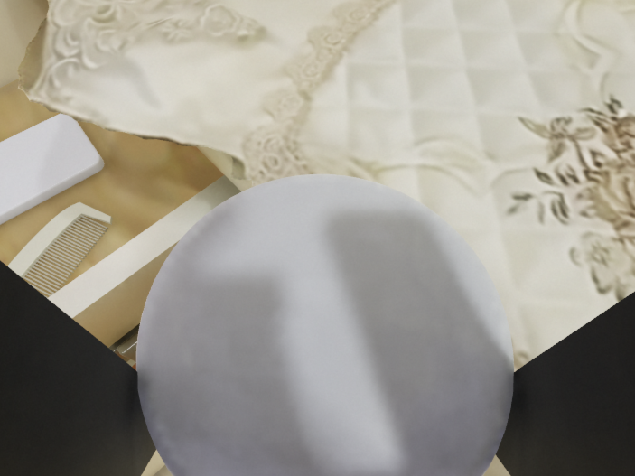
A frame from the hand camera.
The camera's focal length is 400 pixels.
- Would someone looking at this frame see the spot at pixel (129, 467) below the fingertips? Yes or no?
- yes
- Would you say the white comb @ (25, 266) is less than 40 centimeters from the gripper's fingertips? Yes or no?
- yes
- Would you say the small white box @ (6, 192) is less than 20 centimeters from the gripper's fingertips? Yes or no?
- no
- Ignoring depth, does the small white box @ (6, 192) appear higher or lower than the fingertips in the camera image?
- higher
